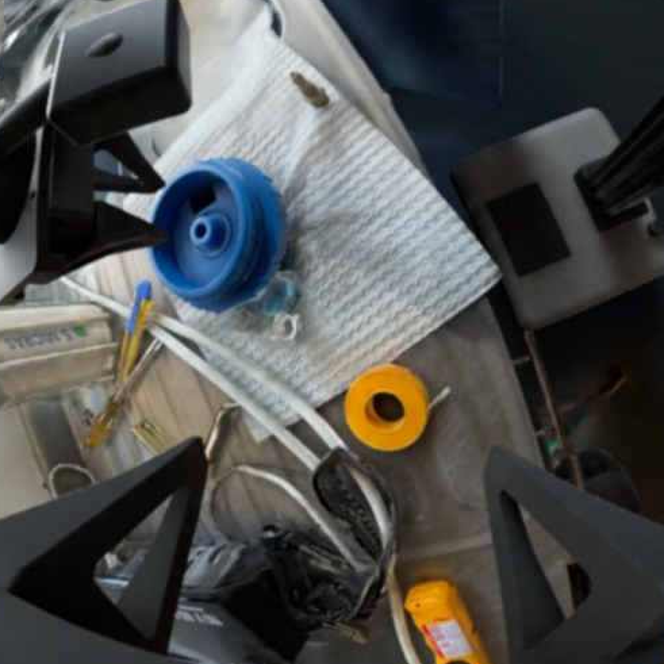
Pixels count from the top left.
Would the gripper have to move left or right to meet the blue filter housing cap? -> left
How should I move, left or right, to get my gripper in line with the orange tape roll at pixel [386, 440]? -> Right, that's it.
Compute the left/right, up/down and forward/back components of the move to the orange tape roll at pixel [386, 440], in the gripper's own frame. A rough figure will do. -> Move the gripper 3cm right, 7cm down and 10cm forward.
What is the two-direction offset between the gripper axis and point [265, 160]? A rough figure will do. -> Go 6cm left and 9cm up.
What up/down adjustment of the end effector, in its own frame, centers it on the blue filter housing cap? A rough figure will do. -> Moving 4cm up aligns it.
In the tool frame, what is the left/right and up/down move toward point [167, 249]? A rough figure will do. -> Correction is 13cm left and 3cm up.
